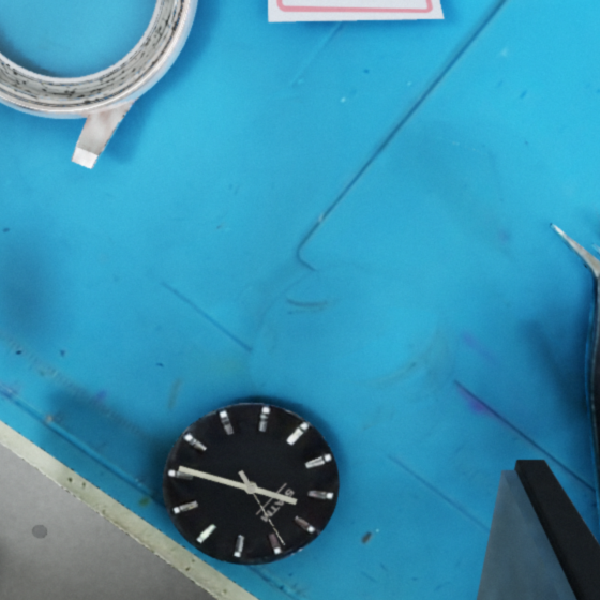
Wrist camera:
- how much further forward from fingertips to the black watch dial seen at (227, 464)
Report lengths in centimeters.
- Approx. 2.7 cm
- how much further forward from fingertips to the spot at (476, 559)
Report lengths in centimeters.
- Approx. 2.7 cm
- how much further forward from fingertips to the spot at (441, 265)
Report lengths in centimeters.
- Approx. 4.1 cm
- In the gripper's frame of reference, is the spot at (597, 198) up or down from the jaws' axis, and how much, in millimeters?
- Up: 40 mm
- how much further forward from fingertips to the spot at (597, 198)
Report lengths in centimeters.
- Approx. 4.4 cm
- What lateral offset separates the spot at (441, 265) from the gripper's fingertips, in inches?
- Right: 1.6 in
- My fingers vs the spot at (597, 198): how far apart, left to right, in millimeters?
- Right: 68 mm
